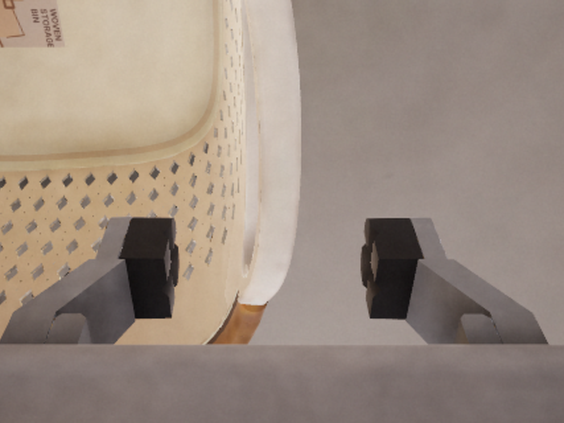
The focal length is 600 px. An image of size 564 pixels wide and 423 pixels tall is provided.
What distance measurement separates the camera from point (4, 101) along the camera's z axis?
0.306 meters

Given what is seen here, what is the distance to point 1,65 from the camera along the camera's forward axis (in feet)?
0.961

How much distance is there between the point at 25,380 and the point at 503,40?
28.5 centimetres

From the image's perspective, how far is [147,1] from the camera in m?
0.279

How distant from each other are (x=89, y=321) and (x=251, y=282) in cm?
6.9

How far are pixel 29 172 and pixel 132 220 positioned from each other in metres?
0.220

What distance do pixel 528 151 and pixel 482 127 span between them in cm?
3.3

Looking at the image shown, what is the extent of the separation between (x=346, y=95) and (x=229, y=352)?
244 millimetres

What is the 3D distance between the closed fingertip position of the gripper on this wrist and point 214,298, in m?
0.090

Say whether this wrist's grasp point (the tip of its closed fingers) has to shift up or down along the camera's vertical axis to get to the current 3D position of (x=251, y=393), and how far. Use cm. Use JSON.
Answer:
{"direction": "down", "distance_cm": 2.0}

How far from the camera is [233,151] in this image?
26.2 centimetres

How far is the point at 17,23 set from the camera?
0.280m

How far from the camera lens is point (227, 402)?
0.275ft

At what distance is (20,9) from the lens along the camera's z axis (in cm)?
27.7

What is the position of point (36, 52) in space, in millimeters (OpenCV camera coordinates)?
(-120, -78, 289)

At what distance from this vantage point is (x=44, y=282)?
0.269 meters

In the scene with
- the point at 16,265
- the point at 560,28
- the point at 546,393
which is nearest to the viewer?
the point at 546,393

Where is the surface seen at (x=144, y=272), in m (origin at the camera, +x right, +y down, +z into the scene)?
(-0.029, 0.013, 0.126)

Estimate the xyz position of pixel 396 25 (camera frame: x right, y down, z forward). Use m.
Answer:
(0.057, -0.092, 0.297)

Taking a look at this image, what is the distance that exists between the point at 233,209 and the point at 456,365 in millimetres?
159

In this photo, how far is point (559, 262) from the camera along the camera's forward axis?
390 millimetres

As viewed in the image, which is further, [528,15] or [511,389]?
[528,15]

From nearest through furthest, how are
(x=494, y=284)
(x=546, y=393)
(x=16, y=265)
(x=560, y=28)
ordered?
(x=546, y=393), (x=16, y=265), (x=560, y=28), (x=494, y=284)

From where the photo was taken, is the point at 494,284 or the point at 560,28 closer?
the point at 560,28

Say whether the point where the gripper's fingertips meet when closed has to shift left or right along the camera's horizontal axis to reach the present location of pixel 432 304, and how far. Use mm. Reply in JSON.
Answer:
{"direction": "right", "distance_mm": 34}

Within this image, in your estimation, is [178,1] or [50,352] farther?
[178,1]

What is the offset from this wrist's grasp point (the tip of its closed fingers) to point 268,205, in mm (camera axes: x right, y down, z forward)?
(0, -7, 7)
